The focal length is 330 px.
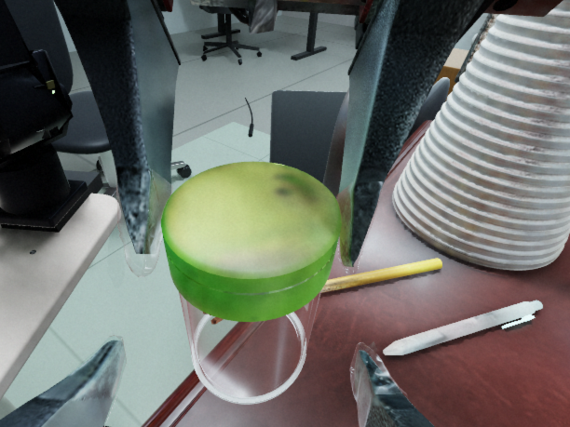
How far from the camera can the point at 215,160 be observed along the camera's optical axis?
1762mm

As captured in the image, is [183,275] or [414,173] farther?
[414,173]

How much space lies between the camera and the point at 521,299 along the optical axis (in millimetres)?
284

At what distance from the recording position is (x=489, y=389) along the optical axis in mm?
224

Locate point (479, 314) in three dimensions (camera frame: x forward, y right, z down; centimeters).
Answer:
(26.9, 15.0, 7.9)

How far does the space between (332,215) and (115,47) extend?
0.224ft

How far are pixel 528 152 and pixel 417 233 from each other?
113 mm

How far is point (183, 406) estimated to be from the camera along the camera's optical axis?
0.653ft

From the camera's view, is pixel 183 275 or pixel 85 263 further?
pixel 85 263

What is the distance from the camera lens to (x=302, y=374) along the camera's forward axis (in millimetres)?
220

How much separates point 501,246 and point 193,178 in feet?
0.945

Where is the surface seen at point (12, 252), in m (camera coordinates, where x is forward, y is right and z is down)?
(0.295, -0.250, 0.036)

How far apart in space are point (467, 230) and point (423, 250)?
0.137ft

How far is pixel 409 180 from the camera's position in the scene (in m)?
0.339

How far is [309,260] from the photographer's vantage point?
79 millimetres

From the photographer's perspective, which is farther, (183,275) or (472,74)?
(472,74)

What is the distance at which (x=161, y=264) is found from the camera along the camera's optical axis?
1.178 m
